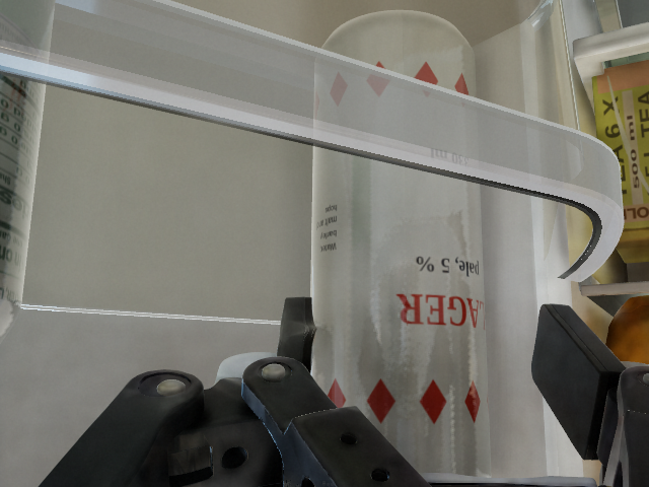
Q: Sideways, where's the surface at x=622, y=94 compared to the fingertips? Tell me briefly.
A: I'd say 8.5 in right.
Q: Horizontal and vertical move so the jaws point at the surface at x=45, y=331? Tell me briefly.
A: Move the gripper 4.4 in left and 0.5 in down.
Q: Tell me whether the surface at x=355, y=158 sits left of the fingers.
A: Yes
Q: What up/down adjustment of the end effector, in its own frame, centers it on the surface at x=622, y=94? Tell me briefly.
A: That's 1.2 in up, gripper frame.
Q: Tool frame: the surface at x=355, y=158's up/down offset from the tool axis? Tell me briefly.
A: Around 1.6 in up, I think.
